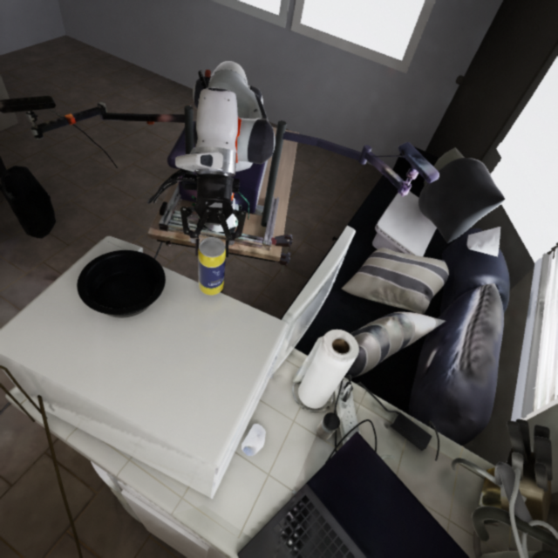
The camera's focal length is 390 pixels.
Operator: Estimate how far from the lens the paper towel roll seen at 324,363 is. Use feet.
Robot: About 3.1 feet.
Operator: How far apart are the paper towel roll seen at 324,363 and the black bowl seen at 111,276 in real space, point to point (feet)?
Robot: About 1.8 feet.
Operator: Do you think the black bowl seen at 111,276 or the gray pillow seen at 453,212 is closer to the camera?
Robot: The black bowl.
Operator: Guess how far the point at 303,409 is from the lens. Use feet.
Robot: About 3.6 feet.
Operator: Q: distance between the gray pillow seen at 453,212 and the point at 17,418 (feet)?
Robot: About 7.7 feet.
Operator: Estimate the depth separation of the point at 23,423 relative to the point at 294,304. Use feet.
Robot: About 2.8 feet.
Operator: Estimate how far from the lens the point at 17,418 is. Use feet.
Robot: About 6.0 feet.
